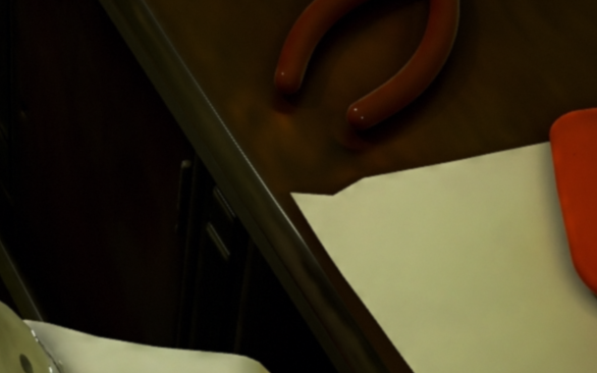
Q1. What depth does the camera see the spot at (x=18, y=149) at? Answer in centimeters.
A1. 83.1 cm

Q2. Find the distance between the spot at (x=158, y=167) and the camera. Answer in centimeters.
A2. 68.8 cm

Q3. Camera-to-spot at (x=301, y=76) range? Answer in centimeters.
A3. 61.5 cm

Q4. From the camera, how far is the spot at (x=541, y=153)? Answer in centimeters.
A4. 61.1 cm

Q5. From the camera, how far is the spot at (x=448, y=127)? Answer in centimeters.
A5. 61.8 cm

